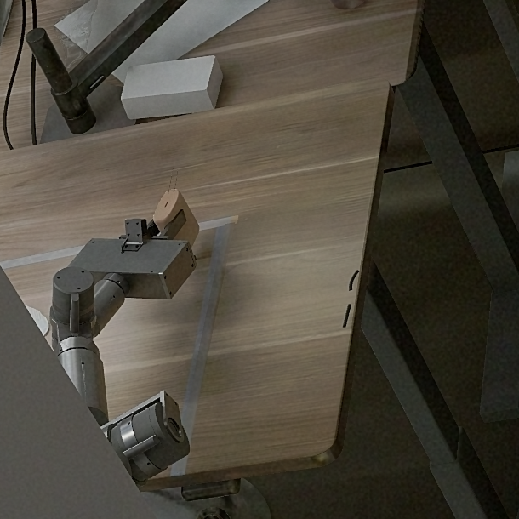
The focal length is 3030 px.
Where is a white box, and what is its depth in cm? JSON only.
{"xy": [185, 91], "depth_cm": 467.4}
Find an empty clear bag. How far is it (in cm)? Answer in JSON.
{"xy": [76, 19], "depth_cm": 497.5}
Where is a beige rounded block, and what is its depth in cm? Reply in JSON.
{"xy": [168, 207], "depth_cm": 433.7}
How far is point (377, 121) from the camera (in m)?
4.444
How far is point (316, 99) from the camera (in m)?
4.537
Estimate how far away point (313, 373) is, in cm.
413.6
